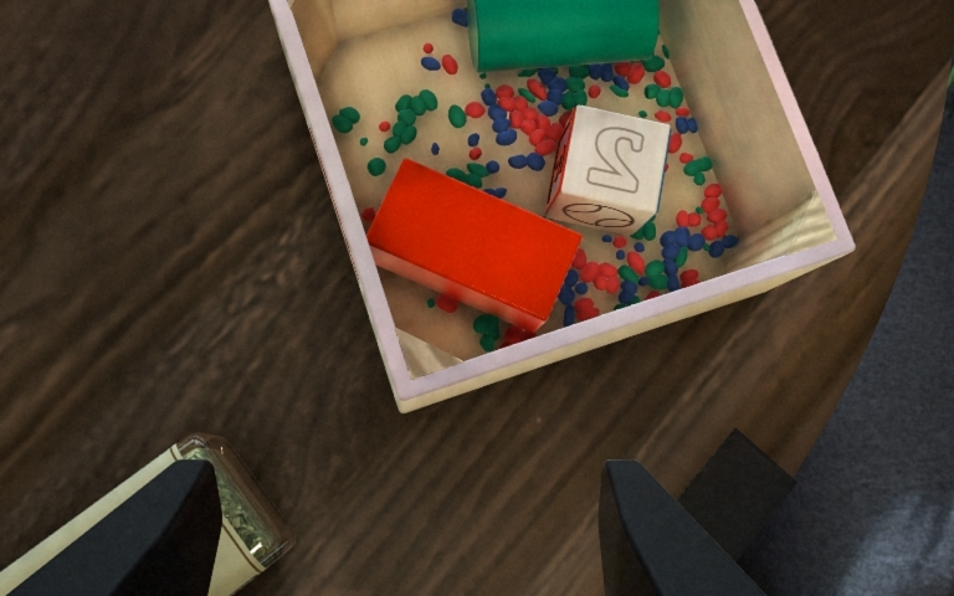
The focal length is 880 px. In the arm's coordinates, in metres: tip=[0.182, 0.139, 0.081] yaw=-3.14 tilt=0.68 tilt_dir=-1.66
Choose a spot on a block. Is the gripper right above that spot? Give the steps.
Block: pixel (631, 162)
Going straight down, the gripper lands at: (408, 470)
Error right in the image ≈ 0.067 m
Error up in the image ≈ 0.094 m
Image right, in the arm's axes = (cos(yaw), sin(yaw)) = (cos(-3.14), sin(-3.14)) = (-1.000, -0.002)
Image up, in the arm's axes = (-sin(yaw), cos(yaw)) = (0.002, -1.000)
Move = error right × image right + error up × image up = 0.067 × (-1.000, -0.002) + 0.094 × (0.002, -1.000) = (-0.067, -0.094) m
Goal = tip + move = (0.182, 0.139) + (-0.067, -0.094) = (0.115, 0.045) m
Length of the move = √((-0.067)² + (-0.094)²) = 0.115 m
Lined up (within 0.02 m)? 0.115 ≥ 0.02, so no
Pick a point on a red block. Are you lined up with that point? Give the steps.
Red block: pixel (430, 216)
Going straight down, the gripper lands at: (408, 470)
Error right in the image ≈ 0.005 m
Error up in the image ≈ 0.075 m
Image right, in the arm's axes = (cos(yaw), sin(yaw)) = (cos(-3.14), sin(-3.14)) = (-1.000, -0.002)
Image up, in the arm's axes = (-sin(yaw), cos(yaw)) = (0.002, -1.000)
Move = error right × image right + error up × image up = 0.005 × (-1.000, -0.002) + 0.075 × (0.002, -1.000) = (-0.005, -0.075) m
Goal = tip + move = (0.182, 0.139) + (-0.005, -0.075) = (0.177, 0.064) m
Length of the move = √((-0.005)² + (-0.075)²) = 0.075 m
Lined up (within 0.02 m)? 0.075 ≥ 0.02, so no
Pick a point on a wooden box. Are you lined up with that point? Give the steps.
Wooden box: pixel (704, 61)
Going straight down, the gripper lands at: (408, 470)
Error right in the image ≈ 0.093 m
Error up in the image ≈ 0.131 m
Image right, in the arm's axes = (cos(yaw), sin(yaw)) = (cos(-3.14), sin(-3.14)) = (-1.000, -0.002)
Image up, in the arm's axes = (-sin(yaw), cos(yaw)) = (0.002, -1.000)
Move = error right × image right + error up × image up = 0.093 × (-1.000, -0.002) + 0.131 × (0.002, -1.000) = (-0.093, -0.131) m
Goal = tip + move = (0.182, 0.139) + (-0.093, -0.131) = (0.089, 0.008) m
Length of the move = √((-0.093)² + (-0.131)²) = 0.161 m
Lined up (within 0.02 m)? 0.161 ≥ 0.02, so no
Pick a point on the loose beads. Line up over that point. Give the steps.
Loose beads: pixel (555, 87)
Going straight down, the gripper lands at: (408, 470)
Error right in the image ≈ 0.048 m
Error up in the image ≈ 0.129 m
Image right, in the arm's axes = (cos(yaw), sin(yaw)) = (cos(-3.14), sin(-3.14)) = (-1.000, -0.002)
Image up, in the arm's axes = (-sin(yaw), cos(yaw)) = (0.002, -1.000)
Move = error right × image right + error up × image up = 0.048 × (-1.000, -0.002) + 0.129 × (0.002, -1.000) = (-0.048, -0.129) m
Goal = tip + move = (0.182, 0.139) + (-0.048, -0.129) = (0.134, 0.010) m
Length of the move = √((-0.048)² + (-0.129)²) = 0.138 m
Lined up before the move (within 0.02 m)? 0.138 ≥ 0.02, so no
